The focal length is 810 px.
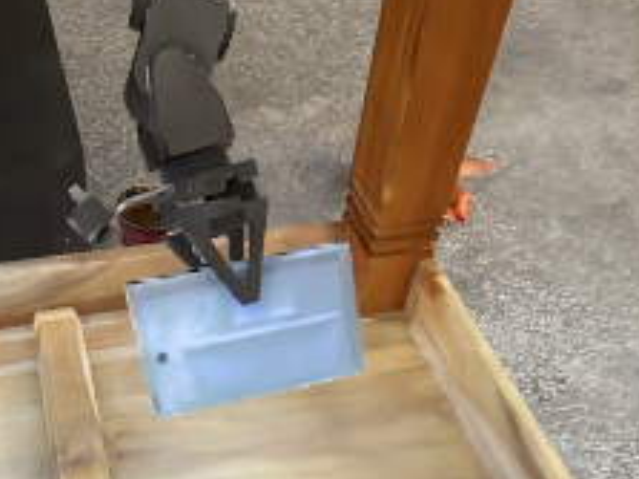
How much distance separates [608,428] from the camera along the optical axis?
1.265 metres

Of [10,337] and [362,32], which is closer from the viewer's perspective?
[10,337]

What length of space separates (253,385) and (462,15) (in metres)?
0.320

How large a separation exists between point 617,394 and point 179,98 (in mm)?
986

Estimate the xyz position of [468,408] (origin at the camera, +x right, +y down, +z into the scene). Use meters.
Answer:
(0.137, 0.157, 0.748)

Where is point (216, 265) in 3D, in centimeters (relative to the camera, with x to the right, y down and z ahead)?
(-7.8, 2.0, 59.9)

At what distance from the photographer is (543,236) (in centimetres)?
157.4

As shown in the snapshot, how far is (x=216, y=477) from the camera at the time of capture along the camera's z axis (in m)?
0.669

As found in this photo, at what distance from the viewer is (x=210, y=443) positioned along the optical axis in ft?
2.277

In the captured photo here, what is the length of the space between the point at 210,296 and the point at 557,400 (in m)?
0.851

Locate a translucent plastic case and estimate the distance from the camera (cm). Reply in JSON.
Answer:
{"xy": [253, 348], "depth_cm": 62.2}

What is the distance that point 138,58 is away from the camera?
60.3 cm

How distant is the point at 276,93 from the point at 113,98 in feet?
1.156

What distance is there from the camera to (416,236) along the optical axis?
0.783 meters

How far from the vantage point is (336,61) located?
1.914 metres

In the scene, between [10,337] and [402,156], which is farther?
[10,337]

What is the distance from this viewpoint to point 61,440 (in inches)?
25.80
